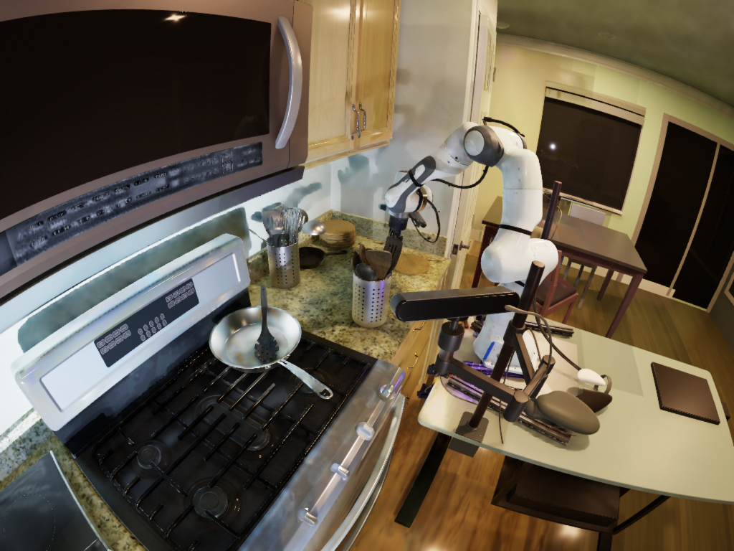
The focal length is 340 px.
i need the depth for the silver frying pan at (235, 326)
Tell me briefly.

About 985 mm from the camera.

Okay, how far behind the dark pasta server at (263, 348) does the door at (488, 41) sit? Tell me briefly.

by 278 mm

what depth is the silver utensil holder at (356, 308) at
Tell me briefly.

Roughly 1069 mm.

Where along the depth axis is the round tan cork trivet at (417, 265), counting from the camera? Tell me briefly.

Roughly 1436 mm.

Pick the nearer of the stove grate at (192, 400) and point (355, 349). Tell me briefly.

The stove grate at (192, 400) is the nearer one.

How far does point (373, 31) lie from the point of view of this shot? Tell me briefly.

I'd say 982 mm.

Let me know the depth of point (424, 154). Tell me briefly.

Close to 1378 mm.

which one closer to camera, point (427, 488) or point (539, 412)? Tell me briefly.

Point (539, 412), by the look of it.

